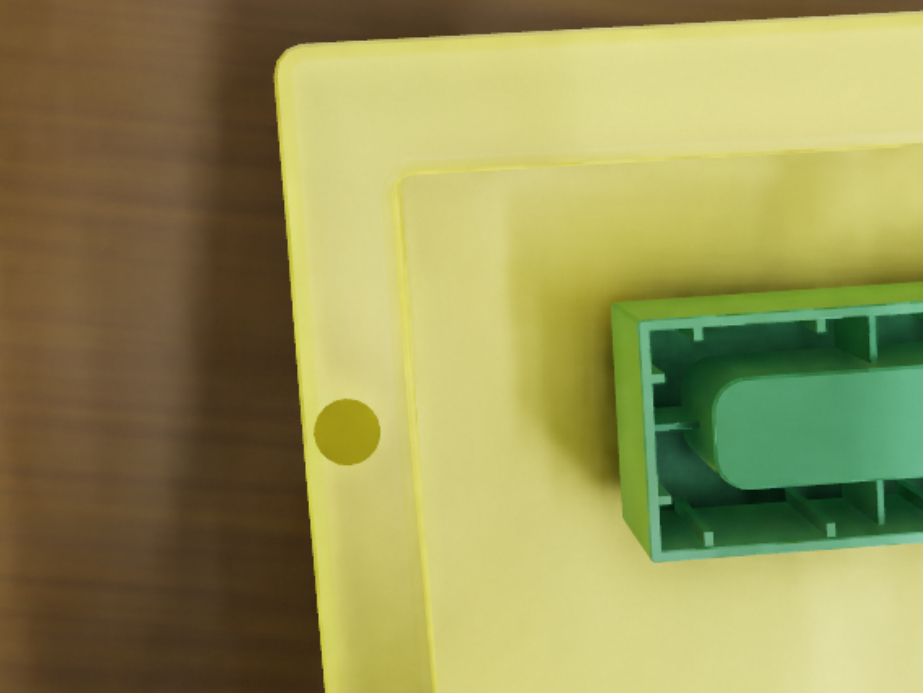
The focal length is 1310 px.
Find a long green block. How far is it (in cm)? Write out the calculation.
Location: (779, 428)
Edge pixels: (866, 285), (883, 546)
Size in pixels = √((883 - 866)² + (546 - 285)²) = 262 px
True size ≈ 3.4 cm
Depth = focal length × true size / size in pixels = 1310 × 3.4 / 262 = 17.0 cm
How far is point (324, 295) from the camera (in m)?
0.110
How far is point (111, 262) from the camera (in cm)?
18.8
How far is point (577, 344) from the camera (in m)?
0.188
